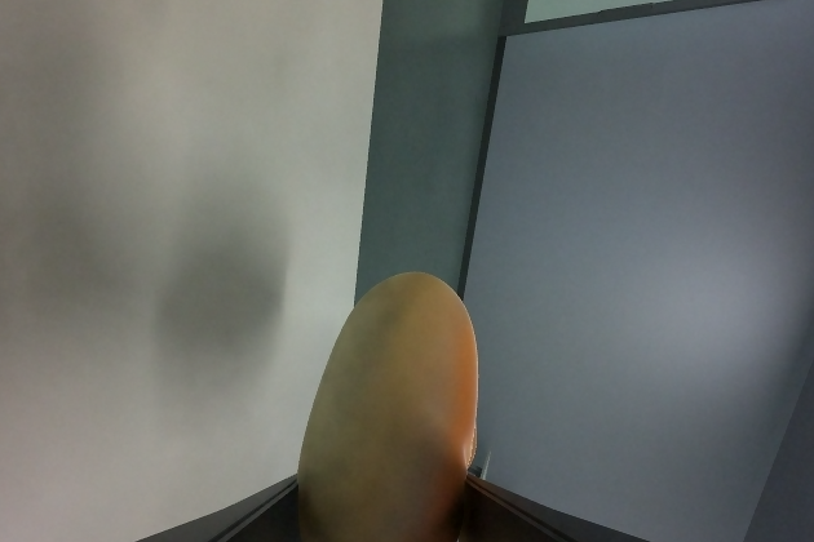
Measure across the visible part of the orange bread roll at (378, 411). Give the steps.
Physical span ≈ 3.8 cm
Edge pixels: (311, 411), (476, 411)
Span in the image = 476 - 311 = 165 px
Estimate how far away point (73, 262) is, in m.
0.122
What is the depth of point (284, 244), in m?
0.218
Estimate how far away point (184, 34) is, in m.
0.141
